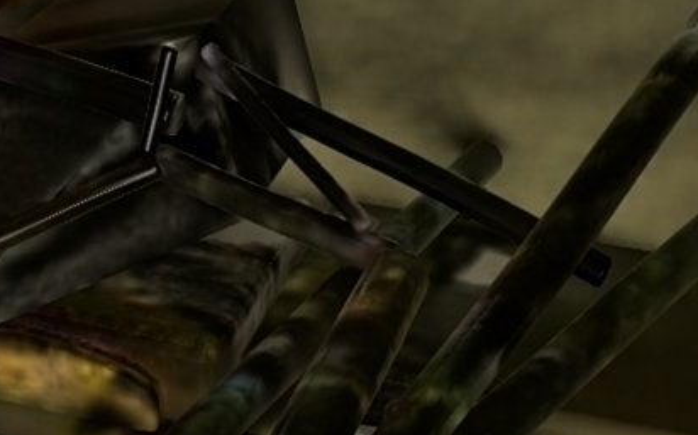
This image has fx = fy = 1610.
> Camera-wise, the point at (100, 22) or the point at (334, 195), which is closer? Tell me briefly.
Going with the point at (334, 195).
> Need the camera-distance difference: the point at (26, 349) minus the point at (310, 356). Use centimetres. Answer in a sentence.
That's about 6.0 cm.
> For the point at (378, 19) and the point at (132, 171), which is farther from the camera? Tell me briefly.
Probably the point at (378, 19).
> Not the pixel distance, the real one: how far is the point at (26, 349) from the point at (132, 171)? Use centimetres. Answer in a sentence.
I'd say 6.0 cm.
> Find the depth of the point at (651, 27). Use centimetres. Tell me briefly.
39.2 cm from the camera.
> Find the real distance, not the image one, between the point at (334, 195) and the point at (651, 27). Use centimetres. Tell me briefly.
Estimated: 11.4 cm.
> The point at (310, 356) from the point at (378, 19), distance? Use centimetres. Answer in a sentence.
It comes to 12.8 cm.
